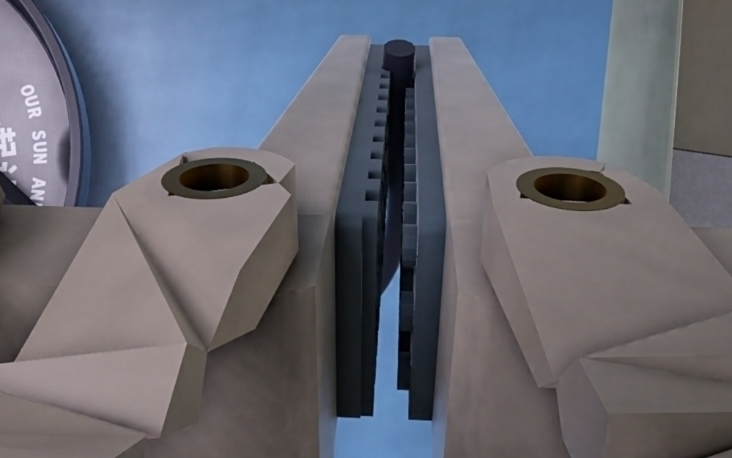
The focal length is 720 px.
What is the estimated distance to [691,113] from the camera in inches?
39.80

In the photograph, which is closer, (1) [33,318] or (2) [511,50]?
(1) [33,318]

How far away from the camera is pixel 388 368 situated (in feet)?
0.535

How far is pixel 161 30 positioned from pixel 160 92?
1.6 cm

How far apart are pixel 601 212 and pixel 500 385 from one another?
1.1 cm

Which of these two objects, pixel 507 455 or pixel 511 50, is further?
pixel 511 50

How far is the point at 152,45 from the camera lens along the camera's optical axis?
17.6 cm

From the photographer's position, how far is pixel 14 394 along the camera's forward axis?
26 millimetres

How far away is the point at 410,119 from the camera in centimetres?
7.8

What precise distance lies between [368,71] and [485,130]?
0.025 m

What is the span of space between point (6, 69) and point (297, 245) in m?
0.153

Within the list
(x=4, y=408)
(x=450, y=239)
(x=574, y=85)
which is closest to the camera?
(x=4, y=408)

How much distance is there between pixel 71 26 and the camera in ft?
0.576

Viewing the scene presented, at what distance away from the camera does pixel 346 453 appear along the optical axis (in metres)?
0.158

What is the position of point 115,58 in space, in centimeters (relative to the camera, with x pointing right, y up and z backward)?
(-6.0, 4.1, -17.5)

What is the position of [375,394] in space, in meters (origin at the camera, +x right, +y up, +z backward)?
(0.002, -0.037, -0.162)

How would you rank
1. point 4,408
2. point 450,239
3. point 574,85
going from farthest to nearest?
point 574,85, point 450,239, point 4,408

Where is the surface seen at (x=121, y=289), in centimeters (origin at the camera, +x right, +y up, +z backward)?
(-1.1, -0.3, -3.2)

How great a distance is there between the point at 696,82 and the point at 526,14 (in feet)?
3.116

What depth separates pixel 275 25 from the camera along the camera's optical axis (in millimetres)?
180

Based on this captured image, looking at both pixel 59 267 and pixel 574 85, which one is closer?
pixel 59 267

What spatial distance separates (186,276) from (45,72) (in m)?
0.155

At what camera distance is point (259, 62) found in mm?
177
